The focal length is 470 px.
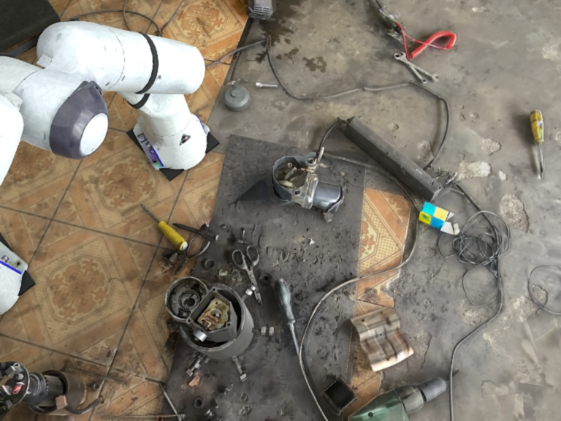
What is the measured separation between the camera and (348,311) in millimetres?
1078

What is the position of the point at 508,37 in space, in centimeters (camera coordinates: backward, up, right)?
(-141.9, 52.5, 69.2)

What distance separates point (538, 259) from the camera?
1.130 meters

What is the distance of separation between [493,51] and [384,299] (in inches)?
33.07

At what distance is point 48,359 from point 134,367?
0.657ft

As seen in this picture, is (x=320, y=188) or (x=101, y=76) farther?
(x=320, y=188)

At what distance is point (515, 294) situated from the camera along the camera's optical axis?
1097mm

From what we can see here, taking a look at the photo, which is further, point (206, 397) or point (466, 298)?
point (466, 298)

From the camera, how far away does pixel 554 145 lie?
49.50 inches

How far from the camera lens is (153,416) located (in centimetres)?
99.6

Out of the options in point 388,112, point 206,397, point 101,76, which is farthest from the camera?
point 388,112

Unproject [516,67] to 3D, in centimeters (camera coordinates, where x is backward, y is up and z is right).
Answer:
(-137.0, 41.9, 69.1)

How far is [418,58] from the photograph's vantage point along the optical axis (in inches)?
54.40

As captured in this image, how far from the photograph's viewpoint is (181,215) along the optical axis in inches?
47.12

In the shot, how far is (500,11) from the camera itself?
1.464 m

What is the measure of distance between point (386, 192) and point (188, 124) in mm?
532

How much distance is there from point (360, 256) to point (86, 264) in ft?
2.217
